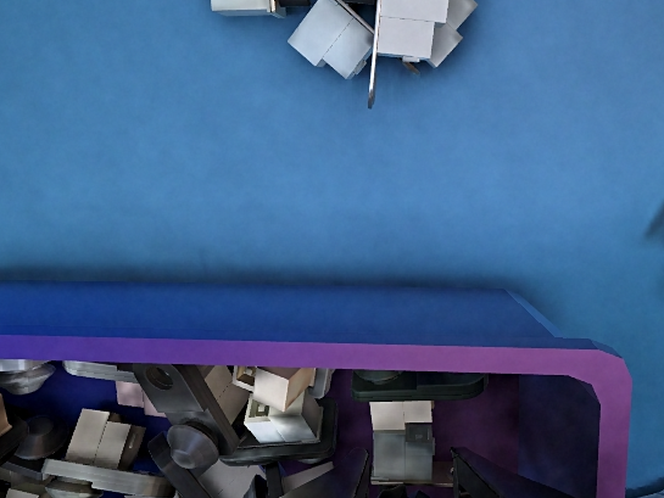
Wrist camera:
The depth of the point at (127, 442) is 20.2 cm.
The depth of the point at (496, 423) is 19.4 cm.
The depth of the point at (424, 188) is 17.7 cm.
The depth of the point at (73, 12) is 17.9 cm.
